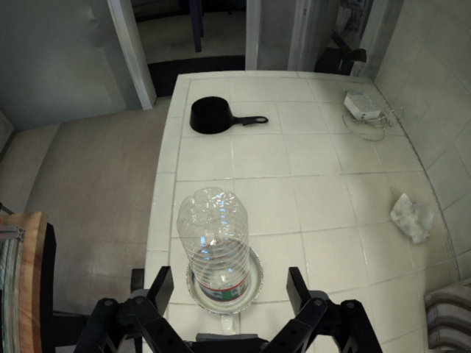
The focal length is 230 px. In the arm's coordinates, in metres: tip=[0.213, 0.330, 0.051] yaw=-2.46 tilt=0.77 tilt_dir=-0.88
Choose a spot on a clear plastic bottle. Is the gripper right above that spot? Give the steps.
Clear plastic bottle: at (218, 273)
Spot straight below the gripper: (231, 276)
Error right in the image ≈ -0.011 m
Error up in the image ≈ 0.000 m
Image right, in the arm's axes = (cos(yaw), sin(yaw)) = (cos(-2.46), sin(-2.46)) = (-0.777, -0.630)
Image up, in the arm's axes = (-sin(yaw), cos(yaw)) = (0.630, -0.777)
Move = error right × image right + error up × image up = -0.011 × (-0.777, -0.630) + 0.000 × (0.630, -0.777) = (0.009, 0.007) m
Target = tip + move = (0.213, 0.330) + (0.009, 0.007) = (0.222, 0.337) m
Distance to move = √(0.009² + 0.007²) = 0.011 m
Lined up (within 0.02 m)? 0.011 < 0.02, so yes
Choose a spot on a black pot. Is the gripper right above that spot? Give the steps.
Black pot: at (216, 109)
Spot straight below the gripper: (231, 276)
Error right in the image ≈ -0.035 m
Error up in the image ≈ 0.332 m
Image right, in the arm's axes = (cos(yaw), sin(yaw)) = (cos(-2.46), sin(-2.46)) = (-0.777, -0.630)
Image up, in the arm's axes = (-sin(yaw), cos(yaw)) = (0.630, -0.777)
Move = error right × image right + error up × image up = -0.035 × (-0.777, -0.630) + 0.332 × (0.630, -0.777) = (0.236, -0.236) m
Target = tip + move = (0.213, 0.330) + (0.236, -0.236) = (0.449, 0.094) m
Distance to move = √(0.236² + (-0.236)²) = 0.334 m
Lined up (within 0.02 m)? 0.334 ≥ 0.02, so no
